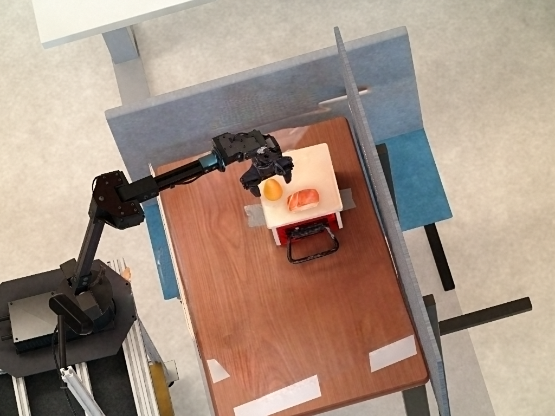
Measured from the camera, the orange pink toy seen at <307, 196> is 3.20 meters away.
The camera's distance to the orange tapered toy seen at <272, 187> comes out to 3.21 meters.
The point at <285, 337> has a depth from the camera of 3.22 meters.
